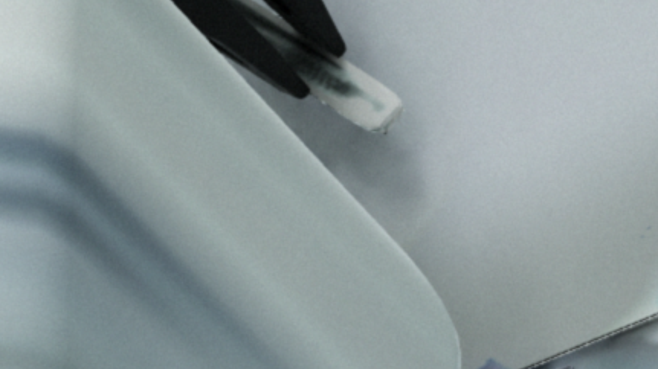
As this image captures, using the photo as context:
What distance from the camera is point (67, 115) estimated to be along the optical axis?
0.610 metres

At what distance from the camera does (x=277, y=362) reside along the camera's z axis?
64.8 centimetres

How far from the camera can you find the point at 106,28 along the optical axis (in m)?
0.635

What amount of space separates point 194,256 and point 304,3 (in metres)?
0.247

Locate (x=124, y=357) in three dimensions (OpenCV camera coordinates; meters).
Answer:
(-0.034, 0.028, 0.595)

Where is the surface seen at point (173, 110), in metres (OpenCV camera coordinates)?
(-0.028, -0.013, 0.648)

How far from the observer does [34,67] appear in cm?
61.1

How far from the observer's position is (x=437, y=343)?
71.9 centimetres

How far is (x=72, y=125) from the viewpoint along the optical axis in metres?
0.609

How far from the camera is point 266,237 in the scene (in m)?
0.664

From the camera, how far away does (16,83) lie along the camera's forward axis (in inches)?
23.93

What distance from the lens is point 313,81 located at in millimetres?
888

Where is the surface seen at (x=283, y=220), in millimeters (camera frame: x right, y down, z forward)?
(-9, 7, 673)
